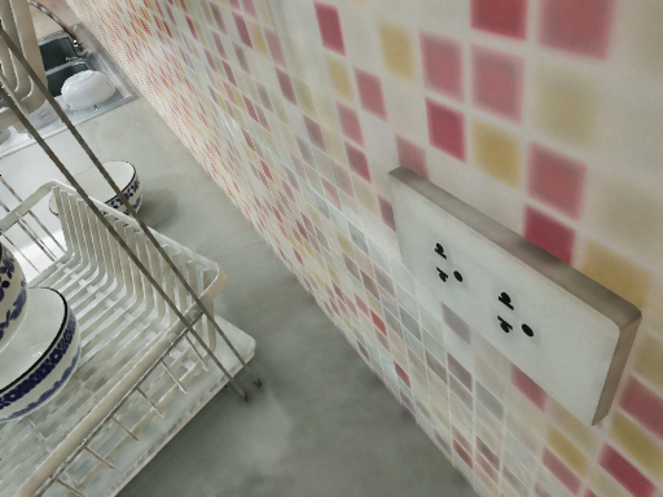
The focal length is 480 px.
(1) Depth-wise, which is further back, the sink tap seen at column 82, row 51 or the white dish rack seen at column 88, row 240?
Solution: The sink tap
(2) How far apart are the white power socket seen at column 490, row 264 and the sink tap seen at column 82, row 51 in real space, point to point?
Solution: Around 189.3 centimetres
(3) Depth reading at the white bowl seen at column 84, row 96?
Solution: Around 130.0 centimetres
